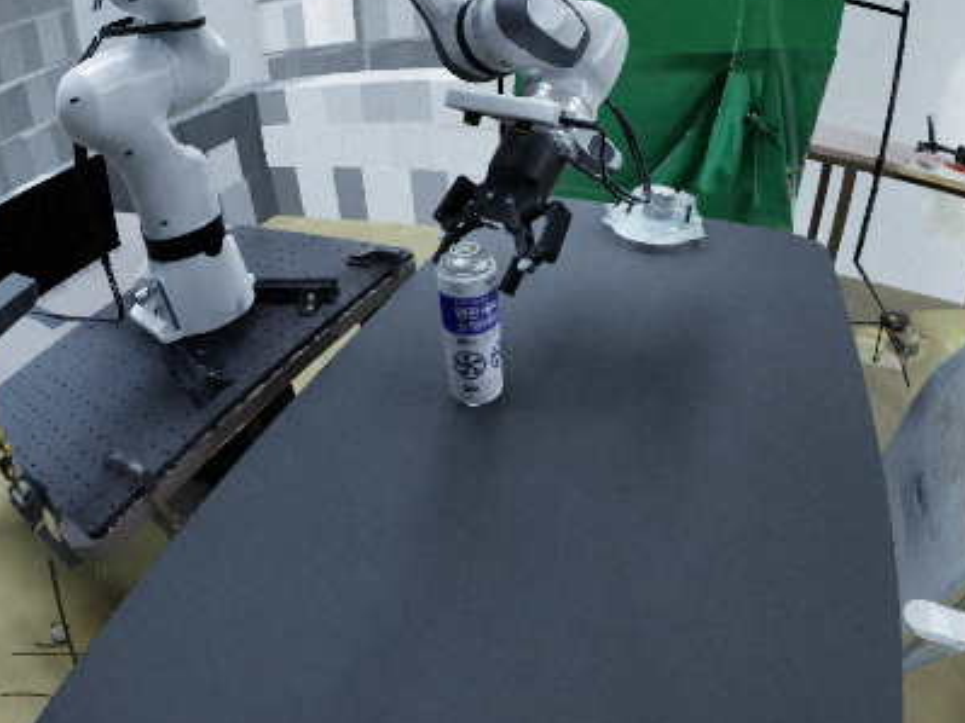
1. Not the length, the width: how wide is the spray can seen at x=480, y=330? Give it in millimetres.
57mm
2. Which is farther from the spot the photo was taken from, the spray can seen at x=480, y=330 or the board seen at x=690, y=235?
the board
